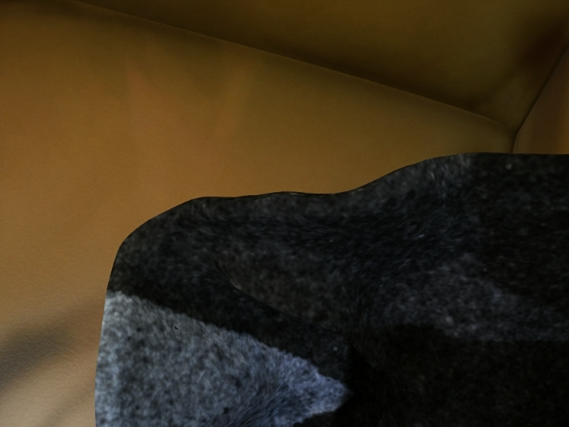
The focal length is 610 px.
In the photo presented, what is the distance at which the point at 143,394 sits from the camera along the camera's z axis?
10.9 centimetres

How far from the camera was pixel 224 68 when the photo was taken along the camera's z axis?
57.1 cm

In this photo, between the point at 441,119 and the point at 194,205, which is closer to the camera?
the point at 194,205

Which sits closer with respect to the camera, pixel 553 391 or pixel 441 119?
pixel 553 391

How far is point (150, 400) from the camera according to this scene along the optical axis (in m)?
0.11

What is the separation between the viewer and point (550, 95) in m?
0.48

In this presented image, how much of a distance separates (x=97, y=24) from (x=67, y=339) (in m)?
0.30

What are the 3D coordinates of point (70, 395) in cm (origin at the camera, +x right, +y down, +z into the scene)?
(-16.9, 14.4, 47.9)

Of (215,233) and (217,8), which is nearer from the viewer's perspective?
(215,233)

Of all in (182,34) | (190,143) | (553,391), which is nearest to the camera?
(553,391)

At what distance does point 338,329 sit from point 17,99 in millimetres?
537

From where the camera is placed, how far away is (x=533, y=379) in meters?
0.12

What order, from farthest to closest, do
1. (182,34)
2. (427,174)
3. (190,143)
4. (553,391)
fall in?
(182,34)
(190,143)
(553,391)
(427,174)

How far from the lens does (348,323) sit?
11.4cm

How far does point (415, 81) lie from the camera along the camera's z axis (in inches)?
21.55

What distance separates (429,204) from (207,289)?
4.8cm

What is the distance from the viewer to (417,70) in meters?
0.54

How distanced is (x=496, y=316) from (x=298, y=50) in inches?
18.86

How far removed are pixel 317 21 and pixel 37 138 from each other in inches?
10.72

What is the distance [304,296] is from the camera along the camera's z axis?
0.11 m

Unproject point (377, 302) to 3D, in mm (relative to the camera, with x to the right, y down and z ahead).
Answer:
(18, 18, 121)

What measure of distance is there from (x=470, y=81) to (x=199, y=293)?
46.0cm

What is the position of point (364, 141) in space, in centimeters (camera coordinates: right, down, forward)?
(7.1, -6.4, 54.1)
